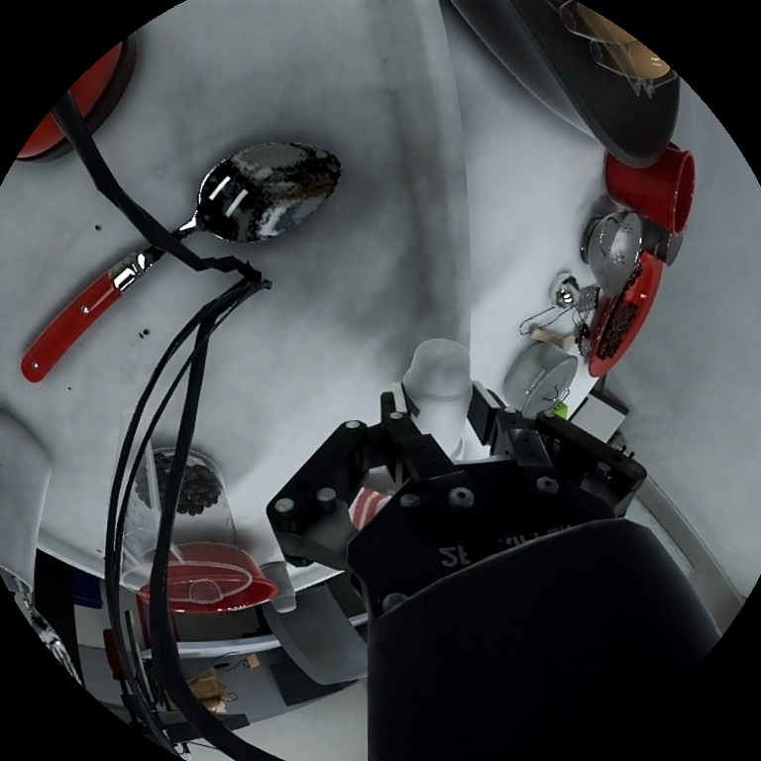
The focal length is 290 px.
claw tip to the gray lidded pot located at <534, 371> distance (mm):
156
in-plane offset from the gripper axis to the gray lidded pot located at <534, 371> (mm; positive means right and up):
[124, -18]
